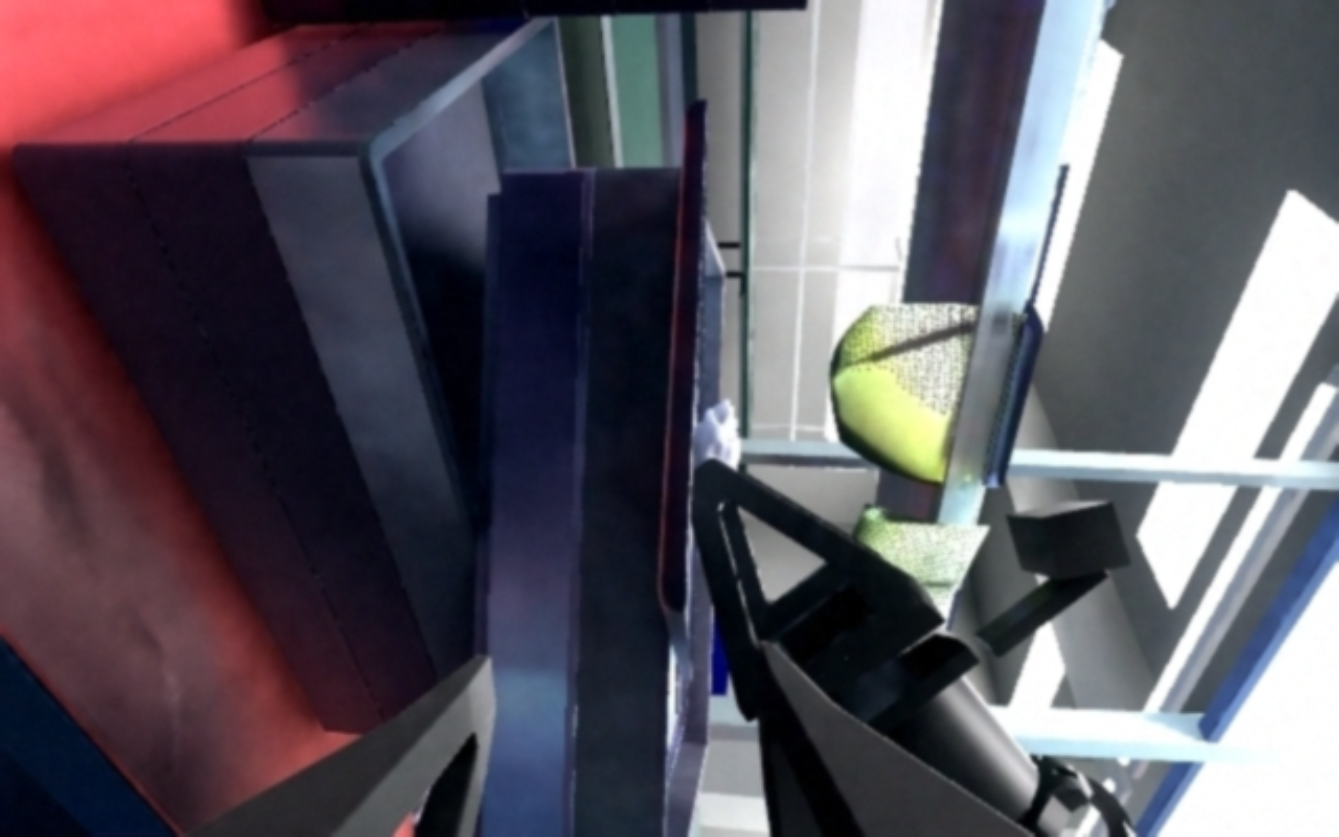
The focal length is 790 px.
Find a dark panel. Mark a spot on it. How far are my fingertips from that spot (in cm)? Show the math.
Where the fingertips would meet: at (624, 675), depth ≈ 15.7 cm
Dark panel: at (693, 214), depth ≈ 22.3 cm
Ahead = object depth - fingertip depth = 22.3 - 15.7 = 6.6 cm
Right of the fingertips ≈ 1.6 cm
Down from the fingertips ≈ -10.9 cm
Straight-line distance = sqrt(ahead^2 + right^2 + down^2) = sqrt(6.6^2 + 1.6^2 + (-10.9)^2) = 12.8 cm
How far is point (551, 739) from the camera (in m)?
0.30
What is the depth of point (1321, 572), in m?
0.74
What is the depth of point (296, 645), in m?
0.37
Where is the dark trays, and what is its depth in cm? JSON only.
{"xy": [151, 212], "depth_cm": 23.8}
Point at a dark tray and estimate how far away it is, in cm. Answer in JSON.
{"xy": [528, 381], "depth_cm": 29.6}
